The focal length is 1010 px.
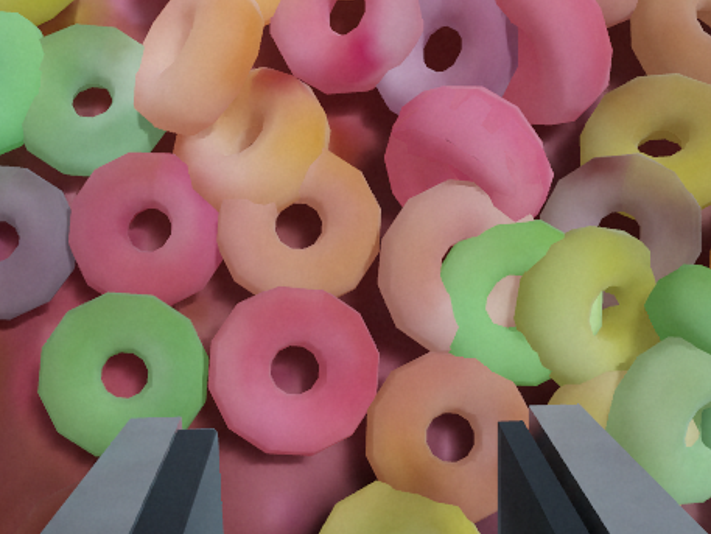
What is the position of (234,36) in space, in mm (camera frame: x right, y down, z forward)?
(-13, -24, 106)

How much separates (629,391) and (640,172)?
0.02m

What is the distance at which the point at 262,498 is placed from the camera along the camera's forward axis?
0.355ft

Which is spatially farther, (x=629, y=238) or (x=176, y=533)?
(x=629, y=238)

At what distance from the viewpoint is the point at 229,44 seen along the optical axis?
0.10m

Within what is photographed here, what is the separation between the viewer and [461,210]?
0.340ft

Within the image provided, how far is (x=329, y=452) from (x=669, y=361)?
3.7 centimetres

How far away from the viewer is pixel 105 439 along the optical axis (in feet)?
0.34

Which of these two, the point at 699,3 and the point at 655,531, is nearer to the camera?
the point at 655,531

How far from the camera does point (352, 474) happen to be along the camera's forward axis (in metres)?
0.11

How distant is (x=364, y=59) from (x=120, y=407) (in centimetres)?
4.6

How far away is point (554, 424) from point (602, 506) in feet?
0.05

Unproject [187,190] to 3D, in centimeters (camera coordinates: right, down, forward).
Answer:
(-1.8, -0.8, 10.9)

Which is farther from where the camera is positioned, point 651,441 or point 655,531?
point 651,441

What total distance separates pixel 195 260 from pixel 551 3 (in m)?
0.05

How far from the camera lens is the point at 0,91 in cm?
11.0

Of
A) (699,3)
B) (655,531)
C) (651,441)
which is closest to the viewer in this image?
(655,531)

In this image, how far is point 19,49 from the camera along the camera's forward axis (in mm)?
112

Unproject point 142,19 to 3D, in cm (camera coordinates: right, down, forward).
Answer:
(-2.6, -3.0, 12.5)

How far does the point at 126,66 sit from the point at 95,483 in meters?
0.06

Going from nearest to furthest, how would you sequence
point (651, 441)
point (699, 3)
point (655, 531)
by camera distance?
point (655, 531)
point (651, 441)
point (699, 3)

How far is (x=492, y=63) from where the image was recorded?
0.11 metres

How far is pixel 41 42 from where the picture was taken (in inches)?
4.49
